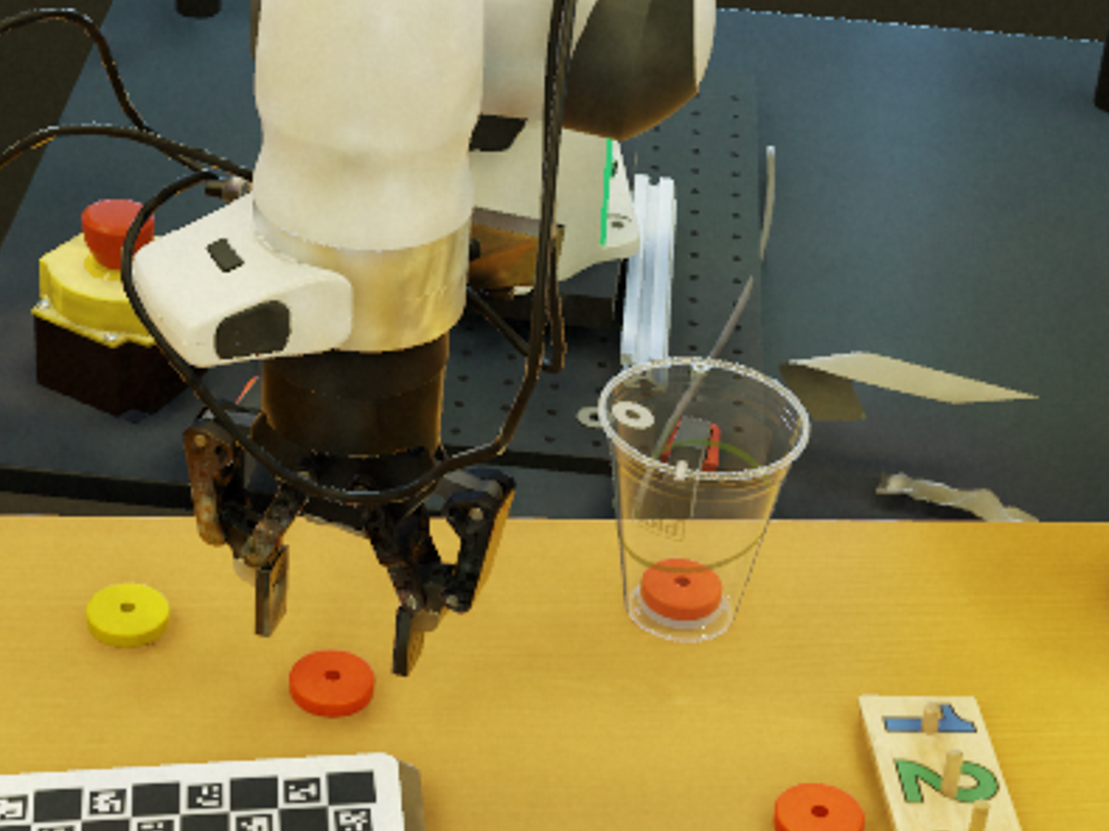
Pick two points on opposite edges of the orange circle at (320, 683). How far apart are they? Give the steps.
True size ~ 3.8 cm
Edge pixels: (289, 683), (375, 683)
Size in the image = 375 - 289 = 86 px
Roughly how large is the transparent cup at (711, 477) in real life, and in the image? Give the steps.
True size ~ 12.3 cm
Edge pixels: (695, 356), (731, 623)
Size in the image = sqrt((731 - 695)**2 + (623 - 356)**2) = 269 px
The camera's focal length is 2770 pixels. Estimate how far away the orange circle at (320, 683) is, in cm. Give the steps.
Depth = focal length * true size / size in the image = 2770 * 3.8 / 86 = 122.4 cm
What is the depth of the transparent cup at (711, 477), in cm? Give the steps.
Depth = focal length * true size / size in the image = 2770 * 12.3 / 269 = 126.7 cm
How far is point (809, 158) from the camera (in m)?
1.785
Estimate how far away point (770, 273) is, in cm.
166.1
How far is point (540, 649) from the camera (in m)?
1.261
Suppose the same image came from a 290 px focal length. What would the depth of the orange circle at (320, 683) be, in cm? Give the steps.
Depth = focal length * true size / size in the image = 290 * 3.8 / 86 = 12.8 cm
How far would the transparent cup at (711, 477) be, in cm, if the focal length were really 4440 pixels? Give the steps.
Depth = focal length * true size / size in the image = 4440 * 12.3 / 269 = 203.0 cm
